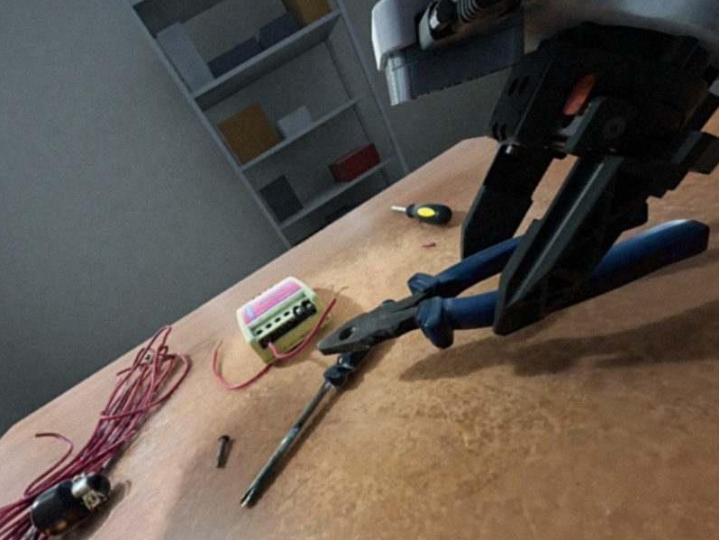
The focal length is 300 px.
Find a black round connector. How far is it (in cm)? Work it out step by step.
Position in the image: (65, 496)
Edges: (58, 483), (83, 520)
Apparent size = √((83 − 58)² + (520 − 483)²) = 45 px
True size ≈ 3.4 cm
Depth = focal length × true size / apparent size = 300 × 3.4 / 45 = 22.7 cm
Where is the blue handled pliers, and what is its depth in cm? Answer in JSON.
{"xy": [437, 301], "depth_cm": 15.3}
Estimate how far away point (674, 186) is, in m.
0.09
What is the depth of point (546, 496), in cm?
11.4
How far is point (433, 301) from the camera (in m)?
0.15
